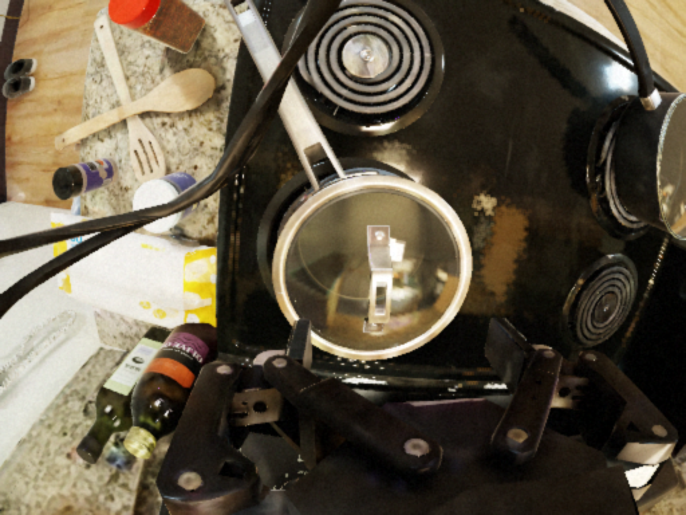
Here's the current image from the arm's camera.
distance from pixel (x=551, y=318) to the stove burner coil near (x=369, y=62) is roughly 45cm
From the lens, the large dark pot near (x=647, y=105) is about 27cm away.
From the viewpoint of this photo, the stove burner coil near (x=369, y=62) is 33cm away.
